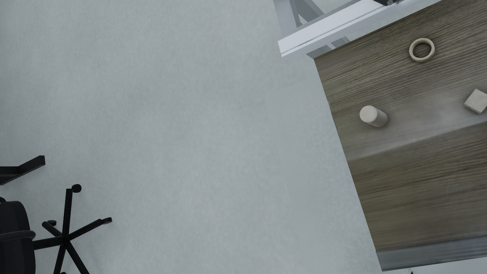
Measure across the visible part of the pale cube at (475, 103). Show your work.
Actual span: about 3.5 cm
Endpoints: (472, 110), (482, 92)
Span in the image = sqrt((482 - 472)^2 + (110 - 92)^2) = 21 px
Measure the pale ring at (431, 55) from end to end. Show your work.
Actual span: about 4.2 cm
Endpoints: (418, 38), (425, 61)
Span in the image = sqrt((425 - 418)^2 + (61 - 38)^2) = 24 px
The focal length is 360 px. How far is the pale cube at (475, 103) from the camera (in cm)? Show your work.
Distance = focal length * actual span / span in the image = 360 * 3.5 / 21 = 60.0 cm
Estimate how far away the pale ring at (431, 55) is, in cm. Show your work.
Distance = focal length * actual span / span in the image = 360 * 4.2 / 24 = 63.0 cm
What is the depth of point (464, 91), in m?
0.613
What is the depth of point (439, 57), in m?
0.637
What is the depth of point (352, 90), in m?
0.716
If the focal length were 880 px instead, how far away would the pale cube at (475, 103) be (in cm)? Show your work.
Distance = focal length * actual span / span in the image = 880 * 3.5 / 21 = 146.7 cm
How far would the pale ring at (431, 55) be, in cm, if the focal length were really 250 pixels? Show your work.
Distance = focal length * actual span / span in the image = 250 * 4.2 / 24 = 43.8 cm
